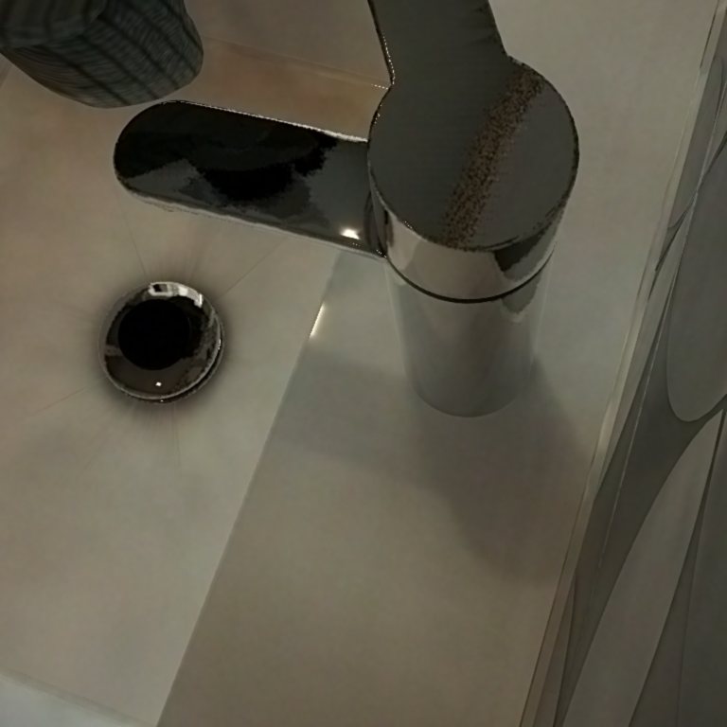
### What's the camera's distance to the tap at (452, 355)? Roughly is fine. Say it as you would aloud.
Twenty-nine centimetres.

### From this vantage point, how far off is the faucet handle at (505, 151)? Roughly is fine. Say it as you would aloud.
Twenty-two centimetres.

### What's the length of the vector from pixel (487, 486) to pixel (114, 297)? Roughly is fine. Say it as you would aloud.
Twenty-eight centimetres.

